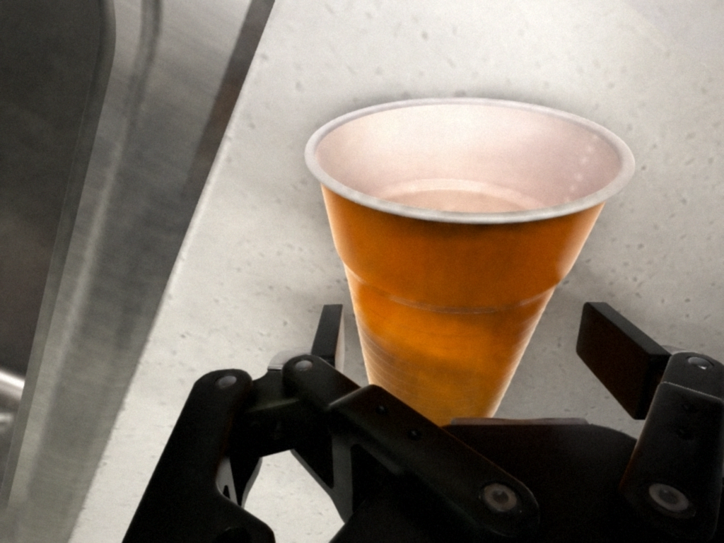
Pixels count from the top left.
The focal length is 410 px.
What is the distance between the camera and the point at (717, 221)? (Unit: inches) Answer in JSON.
Answer: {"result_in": 7.2}
What is the distance between the camera and the point at (32, 423)? (Unit: inches) Answer in JSON.
Answer: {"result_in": 10.0}
What is the distance between the camera and the point at (135, 84)? (Unit: inches) Answer in JSON.
Answer: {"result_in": 6.3}
